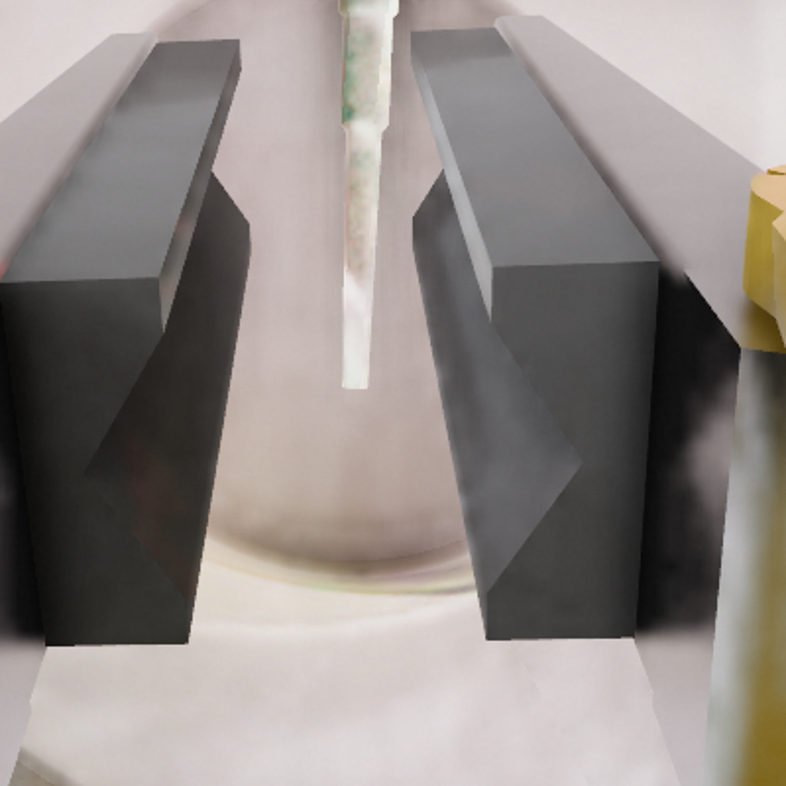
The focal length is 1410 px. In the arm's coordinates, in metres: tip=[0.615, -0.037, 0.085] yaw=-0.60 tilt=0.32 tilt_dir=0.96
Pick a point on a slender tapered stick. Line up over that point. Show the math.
Slender tapered stick: at (362, 59)
Where the gripper would land: (329, 183)
Gap right in the image ≈ 0.004 m
Gap up in the image ≈ 0.015 m
Image right, in the arm's axes = (cos(yaw), sin(yaw)) = (cos(-0.60), sin(-0.60)) = (0.825, -0.565)
Image up, in the arm's axes = (-sin(yaw), cos(yaw)) = (0.565, 0.825)
Move = gap right × image right + gap up × image up = 0.004 × (0.825, -0.565) + 0.015 × (0.565, 0.825) = (0.012, 0.010) m
Target = tip + move = (0.615, -0.037) + (0.012, 0.010) = (0.627, -0.027) m
Length of the move = √(0.012² + 0.010²) = 0.016 m
Lined up before the move (within 0.02 m)? 0.016 < 0.02, so yes
